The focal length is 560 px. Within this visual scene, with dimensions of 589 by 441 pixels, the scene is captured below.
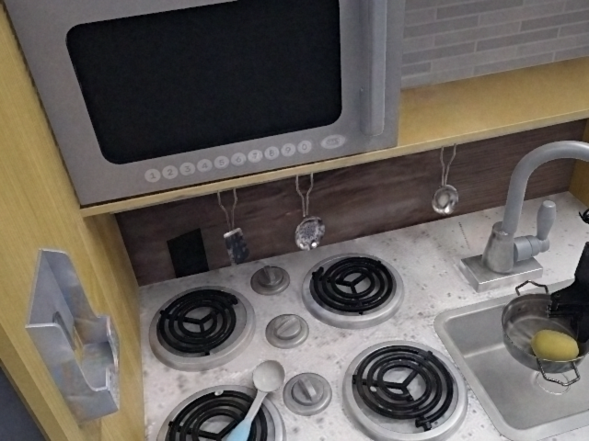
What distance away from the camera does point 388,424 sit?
579 millimetres

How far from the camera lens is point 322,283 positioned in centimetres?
73.4

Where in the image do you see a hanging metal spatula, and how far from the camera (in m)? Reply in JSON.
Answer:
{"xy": [233, 260], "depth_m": 0.712}

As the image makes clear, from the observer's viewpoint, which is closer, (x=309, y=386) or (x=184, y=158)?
(x=184, y=158)

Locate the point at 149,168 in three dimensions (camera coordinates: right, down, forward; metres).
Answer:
(-0.133, -0.048, 0.511)

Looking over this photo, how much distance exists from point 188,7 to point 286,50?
92 mm

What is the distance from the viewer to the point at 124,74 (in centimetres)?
46.4

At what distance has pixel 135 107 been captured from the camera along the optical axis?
483 mm

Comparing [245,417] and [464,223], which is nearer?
[245,417]

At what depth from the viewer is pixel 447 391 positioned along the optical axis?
59.1 centimetres

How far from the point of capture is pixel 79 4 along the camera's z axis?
1.373 ft

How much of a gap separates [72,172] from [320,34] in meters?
0.25

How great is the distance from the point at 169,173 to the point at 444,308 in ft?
1.28

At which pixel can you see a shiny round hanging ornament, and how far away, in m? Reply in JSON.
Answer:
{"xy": [445, 201], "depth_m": 0.774}

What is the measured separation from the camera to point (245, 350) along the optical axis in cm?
67.9

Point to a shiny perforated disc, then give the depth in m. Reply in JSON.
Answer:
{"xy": [315, 243], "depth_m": 0.747}

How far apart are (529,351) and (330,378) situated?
224 millimetres

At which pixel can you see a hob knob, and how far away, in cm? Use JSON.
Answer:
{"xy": [306, 390], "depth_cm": 60.6}

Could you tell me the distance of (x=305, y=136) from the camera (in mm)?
532

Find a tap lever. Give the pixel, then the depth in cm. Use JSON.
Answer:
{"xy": [544, 213], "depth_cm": 70.0}

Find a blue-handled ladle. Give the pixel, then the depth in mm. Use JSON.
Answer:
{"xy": [264, 380], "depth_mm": 619}

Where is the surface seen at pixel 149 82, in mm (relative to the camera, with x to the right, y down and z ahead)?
(-122, -117, 473)

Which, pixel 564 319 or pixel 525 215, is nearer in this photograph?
pixel 564 319
